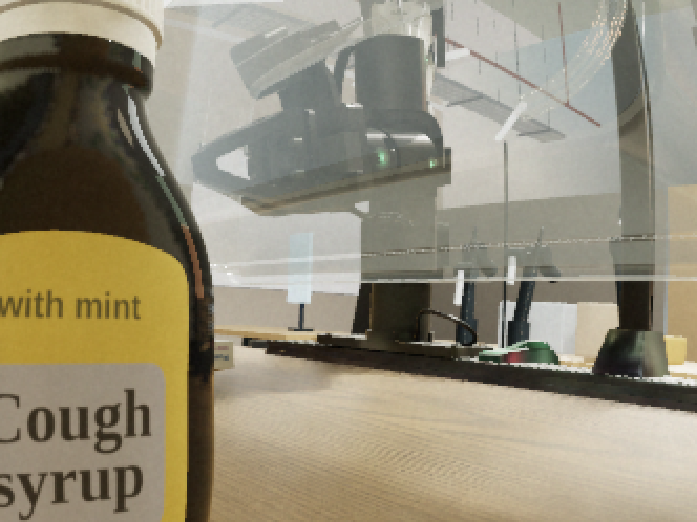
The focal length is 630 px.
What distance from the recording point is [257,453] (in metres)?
0.222

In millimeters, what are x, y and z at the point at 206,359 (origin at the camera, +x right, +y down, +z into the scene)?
(-21, 15, 92)

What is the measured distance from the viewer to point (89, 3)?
3.20 inches

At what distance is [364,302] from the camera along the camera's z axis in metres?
2.198

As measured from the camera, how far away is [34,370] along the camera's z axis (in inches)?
2.85

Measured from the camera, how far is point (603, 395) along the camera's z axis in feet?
1.442

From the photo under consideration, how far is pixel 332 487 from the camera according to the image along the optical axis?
0.183 metres

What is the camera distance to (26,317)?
0.237ft

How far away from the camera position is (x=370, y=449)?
0.241 m

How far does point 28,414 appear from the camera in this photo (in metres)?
0.071

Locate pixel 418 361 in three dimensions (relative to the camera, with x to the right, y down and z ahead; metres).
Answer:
(0.067, 0.093, 0.584)

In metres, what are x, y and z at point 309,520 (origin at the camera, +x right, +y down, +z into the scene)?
(-0.009, 0.066, 0.149)
